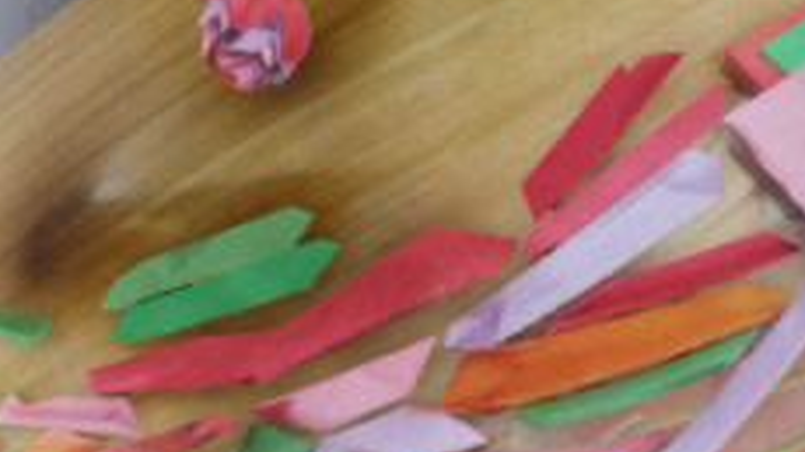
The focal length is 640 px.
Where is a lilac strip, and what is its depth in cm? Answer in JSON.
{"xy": [530, 296], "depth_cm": 17.8}
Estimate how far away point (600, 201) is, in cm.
19.2
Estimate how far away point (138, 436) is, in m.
0.178
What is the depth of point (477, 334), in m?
0.174
